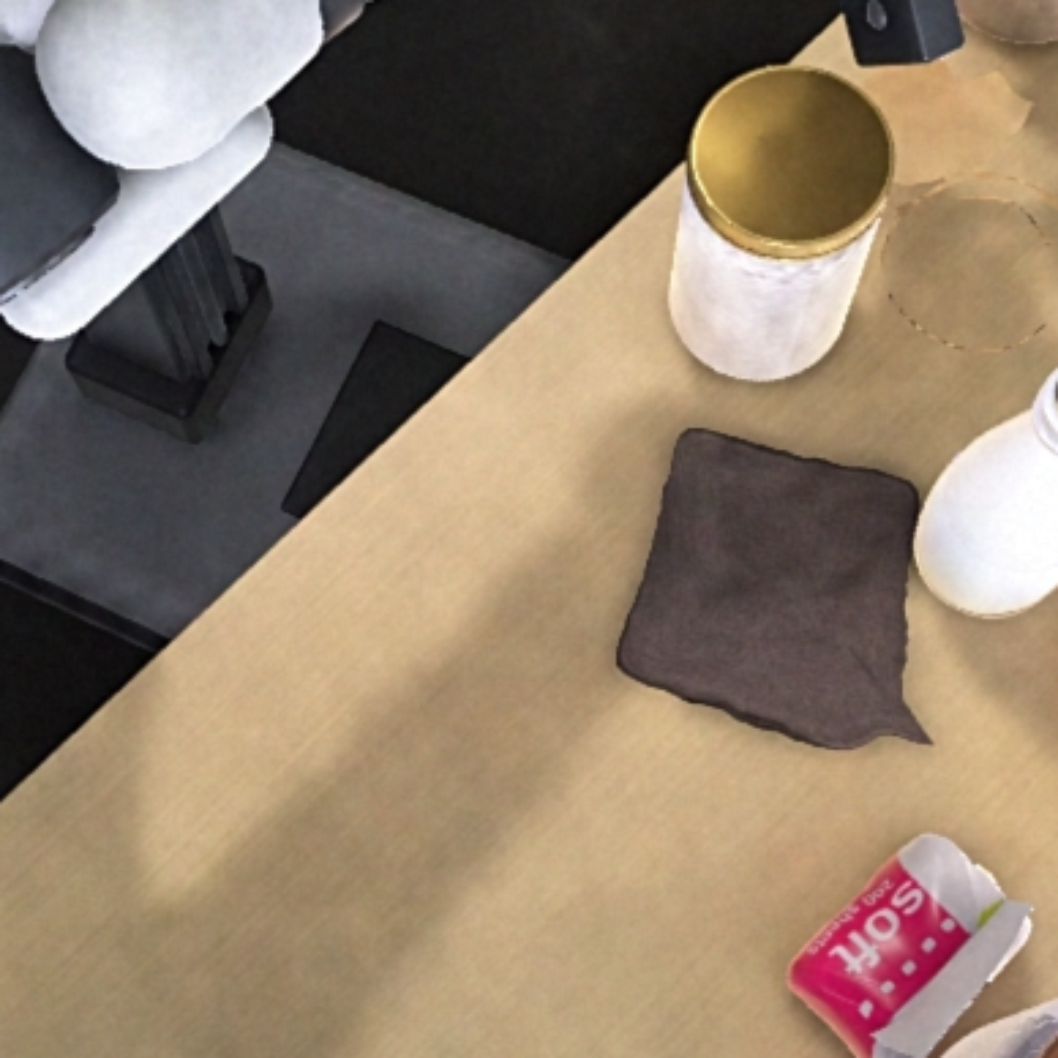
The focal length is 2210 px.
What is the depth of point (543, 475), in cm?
111.1
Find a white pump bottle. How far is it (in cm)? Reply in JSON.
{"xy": [1029, 522], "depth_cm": 93.8}
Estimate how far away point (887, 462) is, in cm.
109.4
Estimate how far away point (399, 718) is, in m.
1.078
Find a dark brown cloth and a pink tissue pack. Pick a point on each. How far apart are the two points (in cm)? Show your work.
Dark brown cloth: pixel (775, 568), depth: about 107.8 cm
Pink tissue pack: pixel (906, 953), depth: about 97.8 cm
Gap across the image: about 16.8 cm
Depth gap = 107.8 - 97.8 = 10.0 cm
Distance = sqrt(gap across the image^2 + depth gap^2) = sqrt(16.8^2 + 10.0^2) = 19.6 cm
